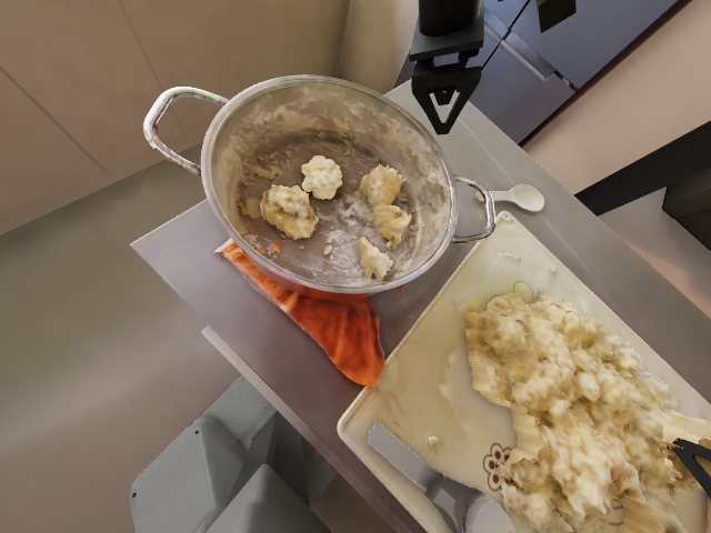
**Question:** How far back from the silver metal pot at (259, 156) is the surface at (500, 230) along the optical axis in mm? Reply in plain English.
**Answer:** Estimated 92 millimetres.

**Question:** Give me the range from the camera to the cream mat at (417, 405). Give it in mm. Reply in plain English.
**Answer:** I'd say 321 millimetres.

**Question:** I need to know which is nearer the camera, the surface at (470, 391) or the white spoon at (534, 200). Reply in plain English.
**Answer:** The surface at (470, 391), by the look of it.

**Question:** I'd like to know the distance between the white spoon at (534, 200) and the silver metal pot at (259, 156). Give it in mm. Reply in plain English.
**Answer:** The distance is about 564 millimetres.

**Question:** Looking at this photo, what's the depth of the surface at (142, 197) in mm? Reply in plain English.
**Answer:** Approximately 1225 millimetres.

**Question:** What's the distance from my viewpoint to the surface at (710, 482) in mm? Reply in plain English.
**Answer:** I'd estimate 220 millimetres.

